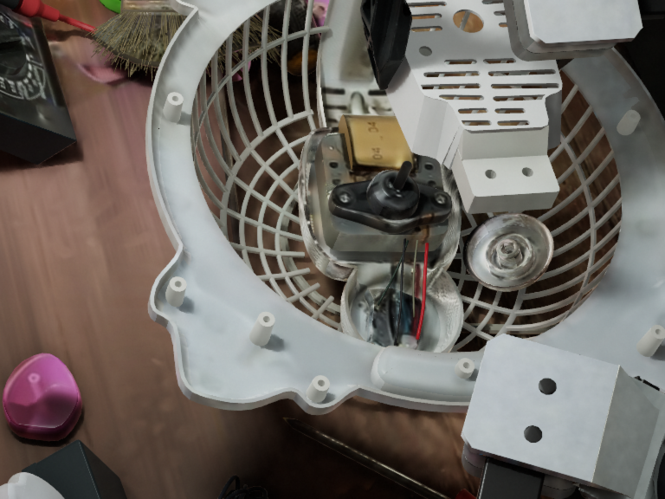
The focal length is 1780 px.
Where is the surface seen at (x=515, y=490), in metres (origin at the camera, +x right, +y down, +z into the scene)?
(0.063, 0.083, 0.611)

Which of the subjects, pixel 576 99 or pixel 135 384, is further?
pixel 576 99

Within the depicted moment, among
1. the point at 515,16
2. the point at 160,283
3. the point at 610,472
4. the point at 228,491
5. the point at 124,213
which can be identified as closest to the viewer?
the point at 610,472

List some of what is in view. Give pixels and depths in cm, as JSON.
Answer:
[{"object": "pink cover", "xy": [47, 387], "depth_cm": 86.2}, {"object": "red screwdriver", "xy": [313, 433], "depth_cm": 85.9}, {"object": "round cap", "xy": [512, 247], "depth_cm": 89.4}, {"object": "white fan housing", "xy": [238, 338], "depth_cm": 76.3}]

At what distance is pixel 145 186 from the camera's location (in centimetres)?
94.0

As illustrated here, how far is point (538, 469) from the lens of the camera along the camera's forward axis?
24.08 inches

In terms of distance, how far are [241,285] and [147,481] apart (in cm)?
13.0

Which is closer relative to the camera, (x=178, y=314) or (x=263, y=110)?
(x=178, y=314)

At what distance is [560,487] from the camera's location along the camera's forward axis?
0.62 m

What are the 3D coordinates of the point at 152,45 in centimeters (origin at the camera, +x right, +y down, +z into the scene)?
(-9.6, -10.8, 94.6)

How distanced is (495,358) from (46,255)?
1.169 ft

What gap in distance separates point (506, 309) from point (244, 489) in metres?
0.16

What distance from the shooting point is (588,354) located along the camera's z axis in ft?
2.62

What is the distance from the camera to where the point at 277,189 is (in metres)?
0.94

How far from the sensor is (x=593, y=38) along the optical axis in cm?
67.7

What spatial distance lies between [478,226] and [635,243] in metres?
0.09

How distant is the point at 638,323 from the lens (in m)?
0.82

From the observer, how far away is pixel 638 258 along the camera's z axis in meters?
0.83
